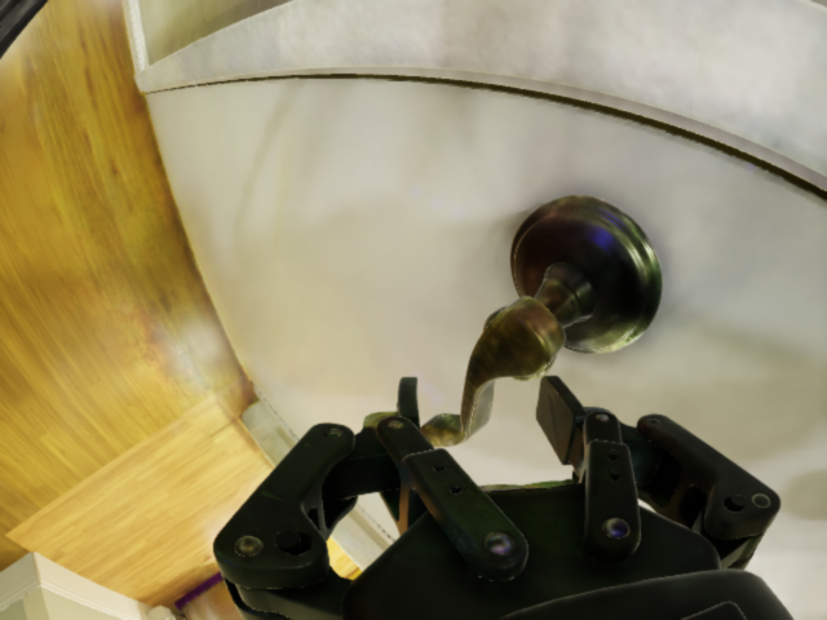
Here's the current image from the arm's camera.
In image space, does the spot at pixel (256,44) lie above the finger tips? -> Yes.
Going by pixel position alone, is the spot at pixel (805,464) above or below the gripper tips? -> The spot at pixel (805,464) appears below the gripper tips in the picture.
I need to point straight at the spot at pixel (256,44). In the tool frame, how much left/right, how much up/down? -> Shift 13.3cm to the left and 19.5cm up.
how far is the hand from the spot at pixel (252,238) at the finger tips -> Estimated at 37.8cm.
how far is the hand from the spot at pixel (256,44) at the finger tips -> Estimated at 25.4cm.
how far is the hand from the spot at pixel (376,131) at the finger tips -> Estimated at 14.2cm.
